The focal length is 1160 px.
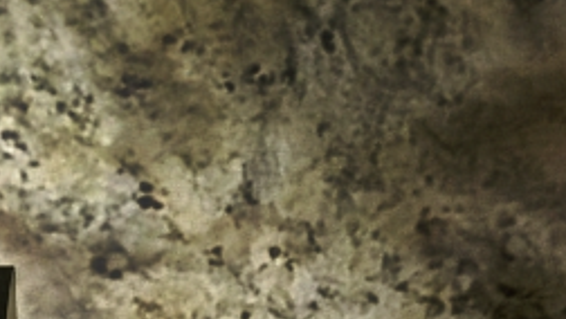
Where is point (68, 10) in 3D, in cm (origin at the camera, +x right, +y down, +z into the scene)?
(-6.6, -4.6, 35.0)

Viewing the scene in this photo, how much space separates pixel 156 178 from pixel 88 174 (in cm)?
2.2

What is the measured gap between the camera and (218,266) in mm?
382

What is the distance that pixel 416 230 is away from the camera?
0.388 m

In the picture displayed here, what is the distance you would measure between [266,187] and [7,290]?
0.785ft

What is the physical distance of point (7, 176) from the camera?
0.363m

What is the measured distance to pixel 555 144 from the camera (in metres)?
0.386

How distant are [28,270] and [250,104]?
0.091 m

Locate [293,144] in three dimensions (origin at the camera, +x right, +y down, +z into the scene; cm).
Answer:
(0.3, -0.5, 37.3)

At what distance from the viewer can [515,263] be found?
39.7 centimetres

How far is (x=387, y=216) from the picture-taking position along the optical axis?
38.5 centimetres

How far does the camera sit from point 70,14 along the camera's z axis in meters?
0.351

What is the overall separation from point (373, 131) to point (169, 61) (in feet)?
0.229

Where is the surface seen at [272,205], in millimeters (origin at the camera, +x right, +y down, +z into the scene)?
(-3, 15, 378)

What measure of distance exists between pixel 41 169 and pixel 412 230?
0.123 meters

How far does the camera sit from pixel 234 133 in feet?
1.212

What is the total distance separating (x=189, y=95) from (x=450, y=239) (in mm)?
100

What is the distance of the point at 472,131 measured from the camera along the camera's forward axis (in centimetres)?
38.0
